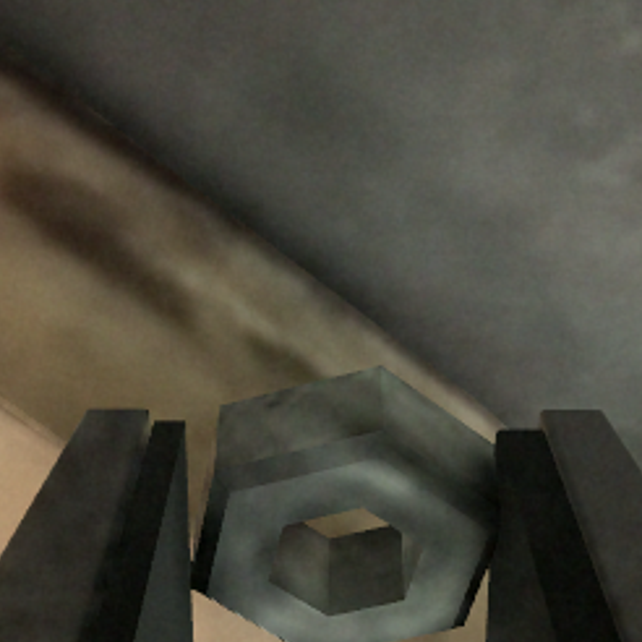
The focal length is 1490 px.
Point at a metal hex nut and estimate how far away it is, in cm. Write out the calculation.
Pixel: (257, 531)
Endpoints: (193, 544), (495, 481)
Size in pixels = sqrt((495 - 193)^2 + (544 - 481)^2) = 309 px
Real size ≈ 2.0 cm
Distance from the camera = focal length * real size / size in pixels = 1490 * 2.0 / 309 = 9.6 cm
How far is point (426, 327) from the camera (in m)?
0.174
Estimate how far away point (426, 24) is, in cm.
14.9
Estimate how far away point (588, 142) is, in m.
0.158
